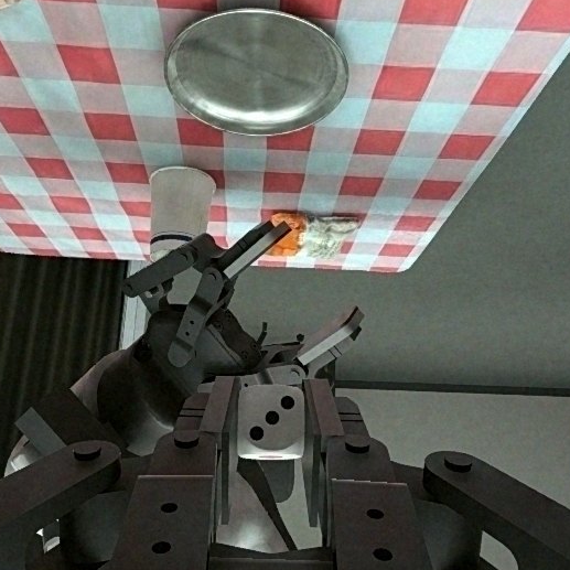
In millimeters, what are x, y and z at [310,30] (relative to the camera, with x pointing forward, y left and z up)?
(397, -17, 176)

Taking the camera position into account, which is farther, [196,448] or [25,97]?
[25,97]

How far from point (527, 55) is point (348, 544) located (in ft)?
1.432

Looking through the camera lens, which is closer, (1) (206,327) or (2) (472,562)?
(2) (472,562)

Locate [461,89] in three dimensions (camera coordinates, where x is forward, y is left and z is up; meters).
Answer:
(0.461, -0.140, 0.155)

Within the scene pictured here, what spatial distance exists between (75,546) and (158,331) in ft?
0.775

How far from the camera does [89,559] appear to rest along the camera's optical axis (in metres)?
0.104

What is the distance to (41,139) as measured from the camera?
21.06 inches

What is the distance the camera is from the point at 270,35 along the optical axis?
40.6 cm

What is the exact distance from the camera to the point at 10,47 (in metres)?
0.423

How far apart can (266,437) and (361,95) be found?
38.5cm

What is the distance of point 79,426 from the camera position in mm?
316

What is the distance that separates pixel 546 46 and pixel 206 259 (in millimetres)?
298

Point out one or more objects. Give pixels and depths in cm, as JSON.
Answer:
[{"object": "steel plate", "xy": [230, 67], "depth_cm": 43.7}, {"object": "white die", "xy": [283, 437], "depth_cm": 14.2}]

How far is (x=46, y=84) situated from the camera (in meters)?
0.461

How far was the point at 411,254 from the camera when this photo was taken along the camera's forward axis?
2.537 feet

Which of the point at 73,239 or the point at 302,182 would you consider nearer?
the point at 302,182

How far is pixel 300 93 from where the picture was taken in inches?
18.22
